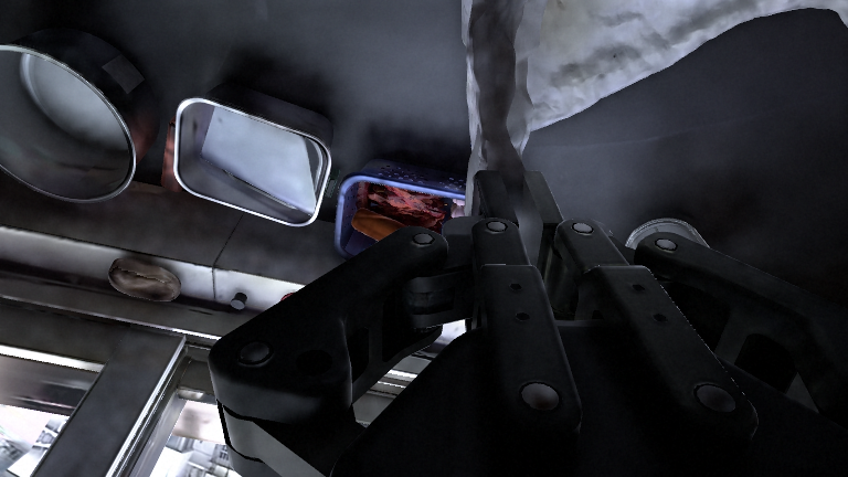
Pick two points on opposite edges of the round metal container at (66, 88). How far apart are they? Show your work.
True span: about 14.6 cm
Edges: (80, 30), (80, 202)
Apparent span = 202 - 30 = 172 px
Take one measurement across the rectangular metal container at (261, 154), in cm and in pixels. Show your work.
True span: about 12.9 cm
Edges: (175, 127), (328, 176)
Apparent span = sqrt((328 - 175)^2 + (176 - 127)^2) = 161 px
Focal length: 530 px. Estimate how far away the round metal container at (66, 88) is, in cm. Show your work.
Depth = focal length * true span / apparent span = 530 * 14.6 / 172 = 45.0 cm
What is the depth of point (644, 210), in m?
0.513
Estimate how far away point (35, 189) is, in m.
0.470
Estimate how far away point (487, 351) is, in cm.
8.7
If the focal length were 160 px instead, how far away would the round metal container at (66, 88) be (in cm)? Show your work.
Depth = focal length * true span / apparent span = 160 * 14.6 / 172 = 13.6 cm
